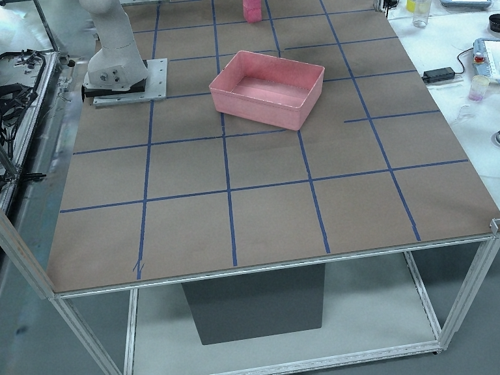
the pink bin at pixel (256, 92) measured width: 0.35m
